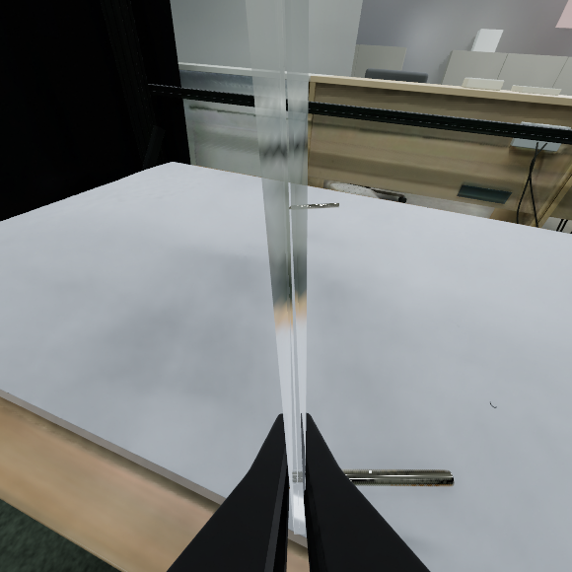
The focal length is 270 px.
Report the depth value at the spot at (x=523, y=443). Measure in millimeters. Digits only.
179
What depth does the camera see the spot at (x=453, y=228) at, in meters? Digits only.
0.428
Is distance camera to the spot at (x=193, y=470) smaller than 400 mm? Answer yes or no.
yes
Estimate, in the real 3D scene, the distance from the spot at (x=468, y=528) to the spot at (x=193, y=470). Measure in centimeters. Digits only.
15.2
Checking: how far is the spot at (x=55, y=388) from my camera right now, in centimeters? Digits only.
19.6
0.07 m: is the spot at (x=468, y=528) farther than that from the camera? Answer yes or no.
yes
